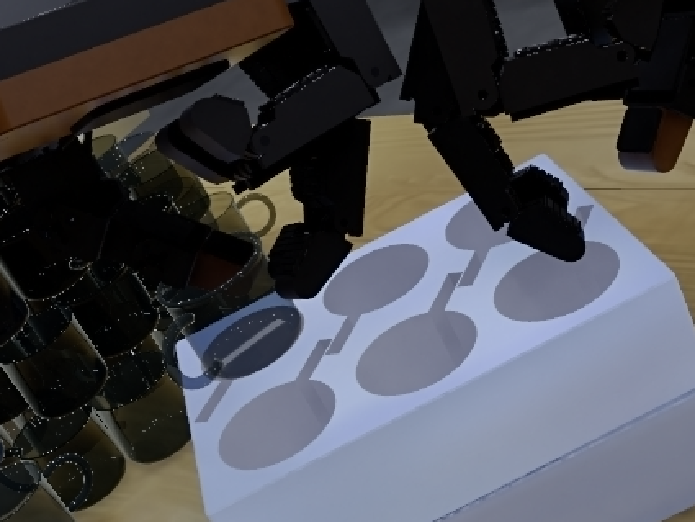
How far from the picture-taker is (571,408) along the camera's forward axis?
513 millimetres

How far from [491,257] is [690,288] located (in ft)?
0.54

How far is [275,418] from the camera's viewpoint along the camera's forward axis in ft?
1.84

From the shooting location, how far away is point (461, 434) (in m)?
0.51

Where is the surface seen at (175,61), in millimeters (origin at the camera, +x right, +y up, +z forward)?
(-61, 71, 437)

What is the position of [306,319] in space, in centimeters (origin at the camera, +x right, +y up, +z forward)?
(-2.0, -2.8, 59.3)

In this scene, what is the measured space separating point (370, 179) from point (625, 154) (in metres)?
0.40

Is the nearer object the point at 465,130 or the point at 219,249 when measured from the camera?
the point at 465,130

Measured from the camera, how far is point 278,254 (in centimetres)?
55.5

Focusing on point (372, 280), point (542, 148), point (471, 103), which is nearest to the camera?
point (471, 103)

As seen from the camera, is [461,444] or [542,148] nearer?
[461,444]

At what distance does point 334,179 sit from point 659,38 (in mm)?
174

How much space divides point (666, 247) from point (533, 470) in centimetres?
24.0

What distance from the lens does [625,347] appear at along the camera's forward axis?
506 mm

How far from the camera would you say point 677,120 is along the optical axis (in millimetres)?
570

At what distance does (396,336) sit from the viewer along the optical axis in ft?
1.83

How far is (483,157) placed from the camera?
524mm

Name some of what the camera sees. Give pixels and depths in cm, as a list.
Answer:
- white foam tray (679, 457): 53.4 cm
